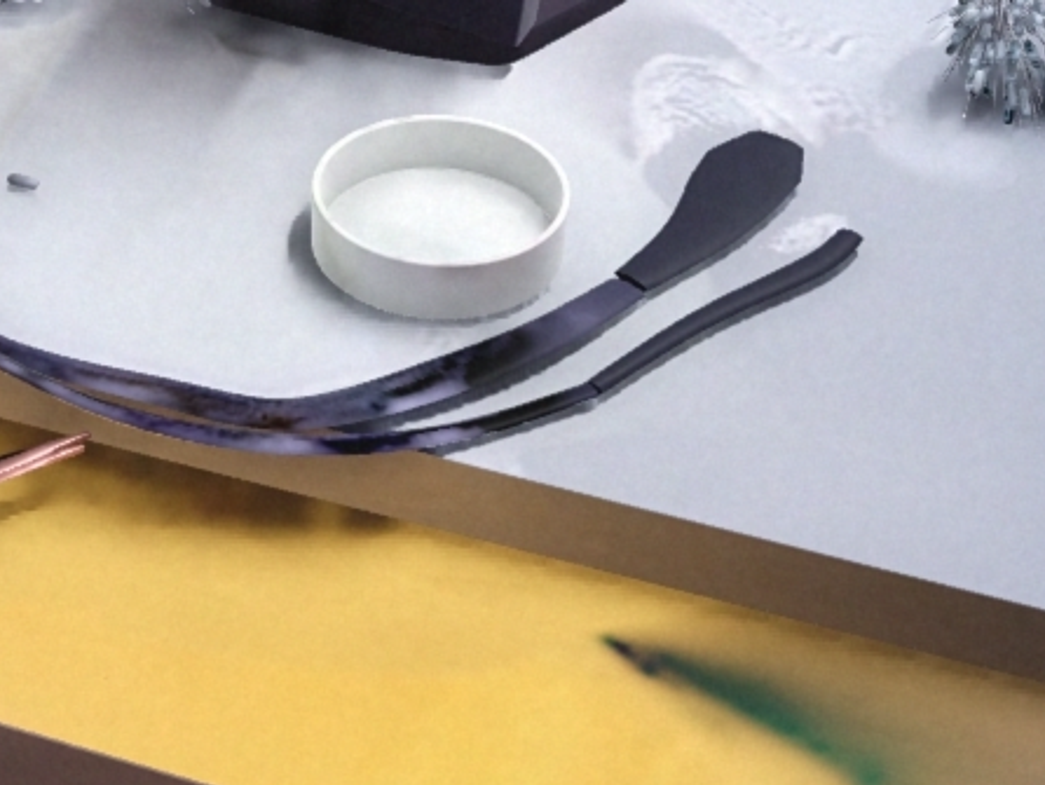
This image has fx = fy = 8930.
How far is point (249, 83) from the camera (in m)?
1.829
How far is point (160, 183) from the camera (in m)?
1.801
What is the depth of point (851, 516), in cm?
172.0
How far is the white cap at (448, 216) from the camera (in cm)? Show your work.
Actual size ~ 5.1 cm
Edge pixels: (312, 216), (569, 216)
Apparent size = 569 - 312 = 257 px
Distance = focal length * actual size / apparent size = 8930 * 5.1 / 257 = 177.2 cm
